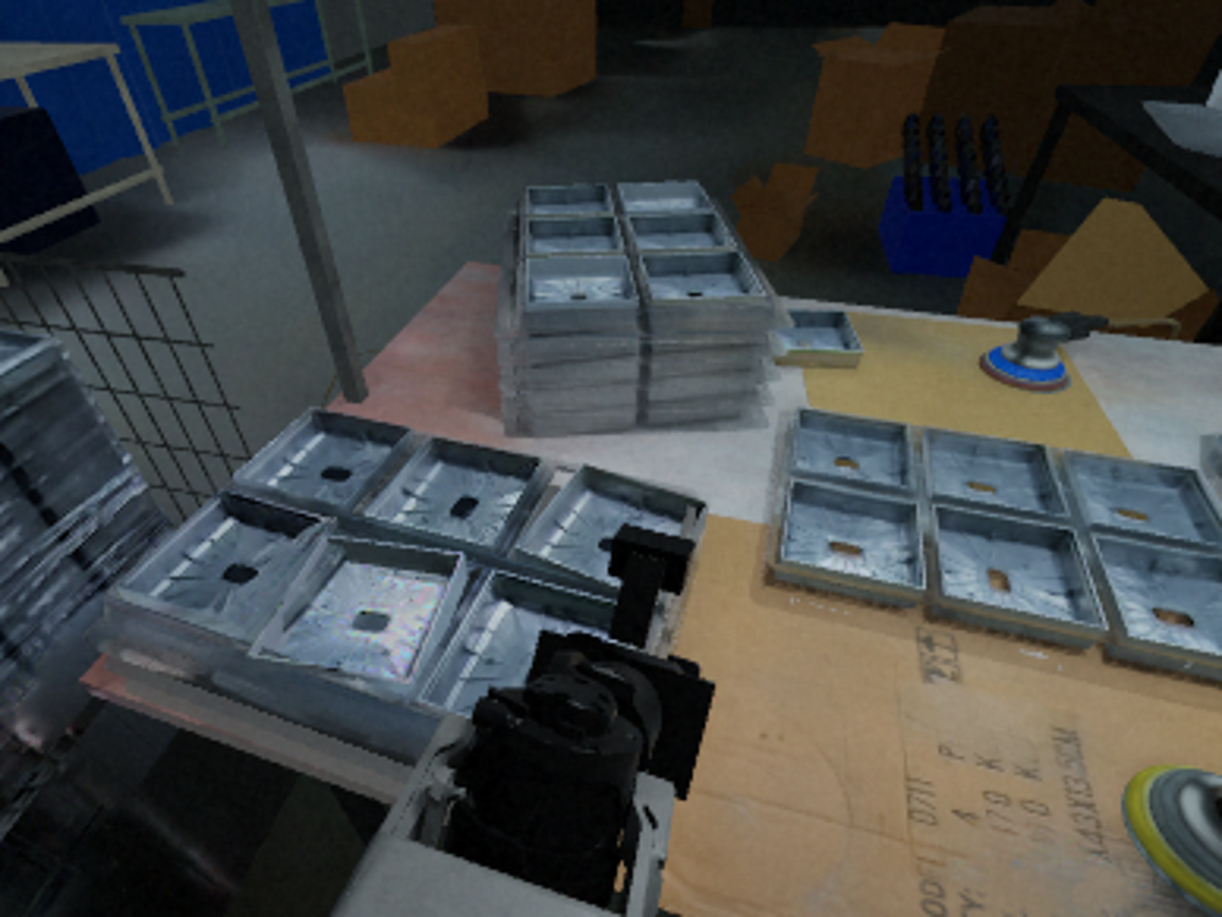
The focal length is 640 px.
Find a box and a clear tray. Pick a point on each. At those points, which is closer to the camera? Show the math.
Box: pixel (1147, 584), depth ≈ 63.1 cm
Clear tray: pixel (707, 376), depth ≈ 80.1 cm
Comparison: 63.1 < 80.1
Closer to the camera: box
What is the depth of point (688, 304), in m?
0.748
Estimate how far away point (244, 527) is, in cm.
62.2
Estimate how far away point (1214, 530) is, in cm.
67.1
